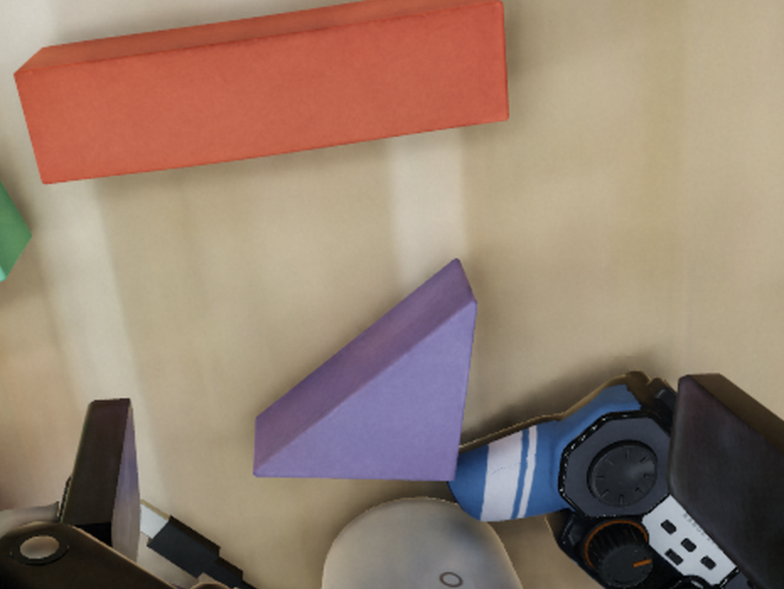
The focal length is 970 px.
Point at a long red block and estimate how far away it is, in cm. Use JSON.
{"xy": [395, 88], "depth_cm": 29.8}
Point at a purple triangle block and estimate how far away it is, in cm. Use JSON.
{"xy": [366, 421], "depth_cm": 34.7}
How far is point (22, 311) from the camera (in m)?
0.371
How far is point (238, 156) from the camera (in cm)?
30.6
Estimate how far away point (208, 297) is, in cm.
36.9
